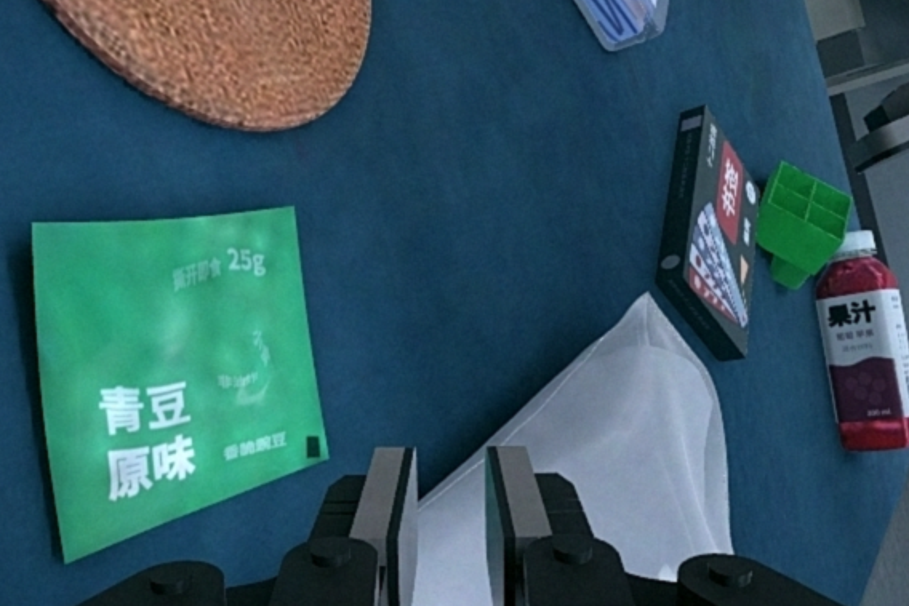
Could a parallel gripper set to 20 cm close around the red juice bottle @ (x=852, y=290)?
Yes

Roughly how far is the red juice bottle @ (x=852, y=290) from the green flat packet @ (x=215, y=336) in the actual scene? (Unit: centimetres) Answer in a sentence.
The actual distance between the red juice bottle @ (x=852, y=290) and the green flat packet @ (x=215, y=336) is close to 62.5 cm.

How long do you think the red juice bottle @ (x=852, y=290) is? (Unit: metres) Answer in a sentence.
In the real world, the longest dimension of the red juice bottle @ (x=852, y=290) is about 0.168 m.

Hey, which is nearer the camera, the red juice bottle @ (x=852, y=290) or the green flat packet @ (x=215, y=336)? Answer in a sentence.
Of the red juice bottle @ (x=852, y=290) and the green flat packet @ (x=215, y=336), nearest the camera position is the green flat packet.

